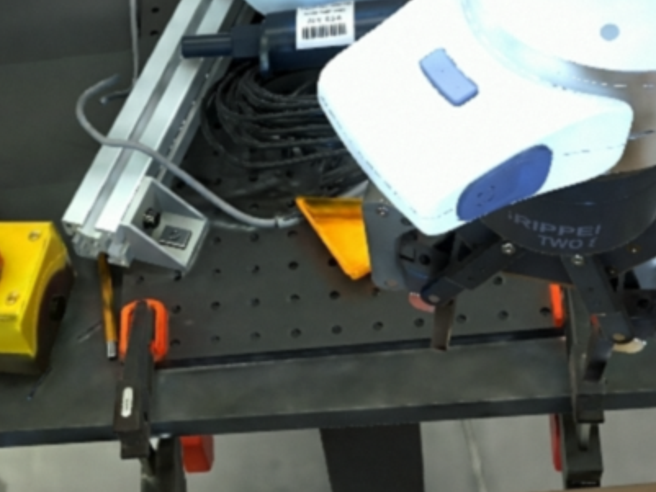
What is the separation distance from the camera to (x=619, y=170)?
389 millimetres

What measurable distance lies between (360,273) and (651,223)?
1.154ft

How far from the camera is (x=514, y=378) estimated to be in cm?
75.9

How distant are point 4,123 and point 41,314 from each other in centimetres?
20.9

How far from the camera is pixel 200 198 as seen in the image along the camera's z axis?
2.796ft

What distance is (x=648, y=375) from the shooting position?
2.467 feet

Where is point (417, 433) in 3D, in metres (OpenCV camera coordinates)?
(0.067, 0.140, 0.939)

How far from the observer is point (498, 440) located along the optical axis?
59.86 inches

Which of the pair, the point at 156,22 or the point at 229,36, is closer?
the point at 229,36

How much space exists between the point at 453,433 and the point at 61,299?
82.3cm

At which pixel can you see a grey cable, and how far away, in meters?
[95, 133], 0.810 meters

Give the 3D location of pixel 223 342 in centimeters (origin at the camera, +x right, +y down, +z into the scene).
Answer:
(-6.5, 6.0, 78.1)

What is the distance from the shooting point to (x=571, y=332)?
749 millimetres

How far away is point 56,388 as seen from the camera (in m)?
0.785

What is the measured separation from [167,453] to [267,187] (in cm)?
19.1

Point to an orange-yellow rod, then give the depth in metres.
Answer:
(103, 270), 0.829 metres

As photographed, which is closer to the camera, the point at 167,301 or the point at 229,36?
the point at 167,301

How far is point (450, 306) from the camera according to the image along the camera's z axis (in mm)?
530

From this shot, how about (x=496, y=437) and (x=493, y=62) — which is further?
(x=496, y=437)
